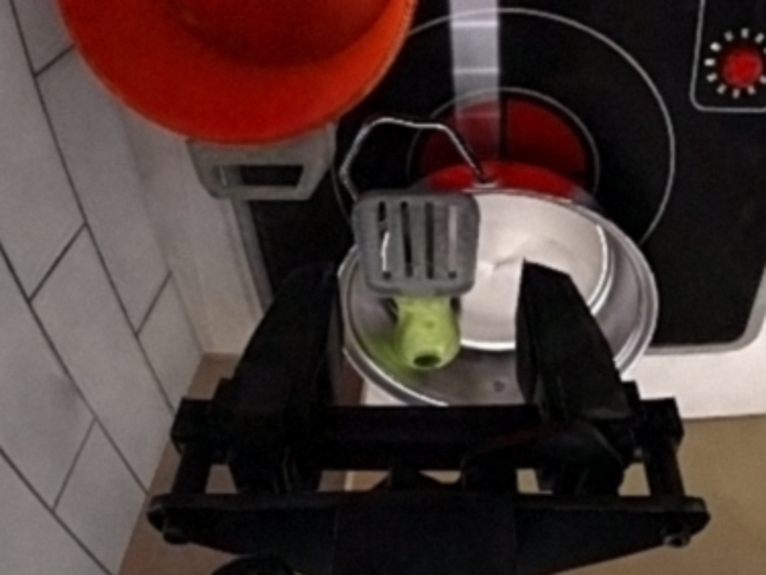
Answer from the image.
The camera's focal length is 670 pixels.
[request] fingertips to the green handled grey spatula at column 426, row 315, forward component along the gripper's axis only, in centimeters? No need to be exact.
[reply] 3
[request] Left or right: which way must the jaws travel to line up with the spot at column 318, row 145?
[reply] left
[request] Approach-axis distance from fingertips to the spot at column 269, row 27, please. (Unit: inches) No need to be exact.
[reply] 2
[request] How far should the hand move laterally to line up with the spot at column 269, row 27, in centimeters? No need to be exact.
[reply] 4 to the left
